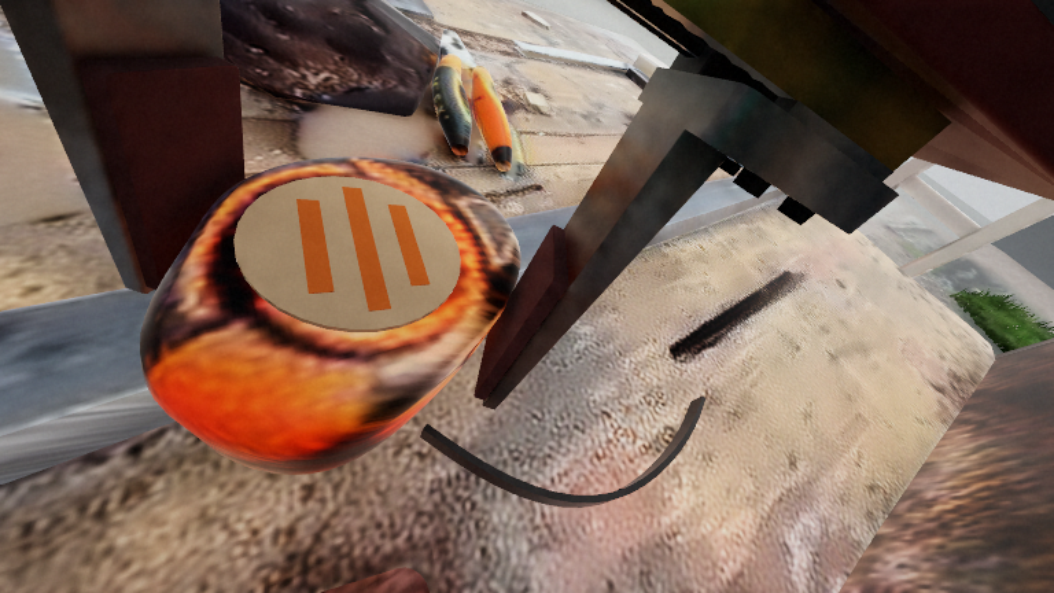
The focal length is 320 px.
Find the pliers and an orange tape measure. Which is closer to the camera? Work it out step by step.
Pliers: pixel (443, 99), depth ≈ 23.8 cm
Orange tape measure: pixel (387, 286), depth ≈ 6.6 cm
Compare the depths: 6.6 < 23.8
Closer to the camera: orange tape measure
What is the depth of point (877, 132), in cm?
3.6
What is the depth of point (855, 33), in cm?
3.4
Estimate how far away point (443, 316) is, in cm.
7.0
